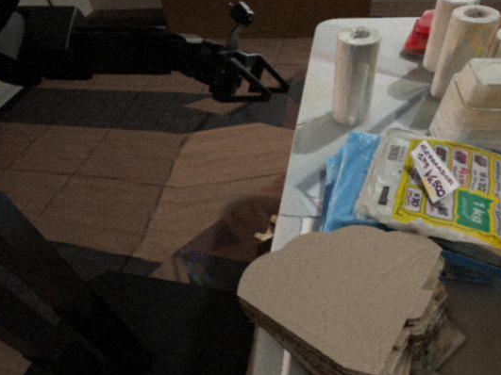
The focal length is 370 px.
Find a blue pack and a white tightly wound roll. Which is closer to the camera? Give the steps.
Blue pack: pixel (354, 183), depth ≈ 62.5 cm
White tightly wound roll: pixel (359, 62), depth ≈ 77.1 cm
Comparison: 62.5 < 77.1
Closer to the camera: blue pack
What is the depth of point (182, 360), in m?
1.009
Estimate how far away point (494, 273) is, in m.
0.551
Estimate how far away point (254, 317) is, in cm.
49.7
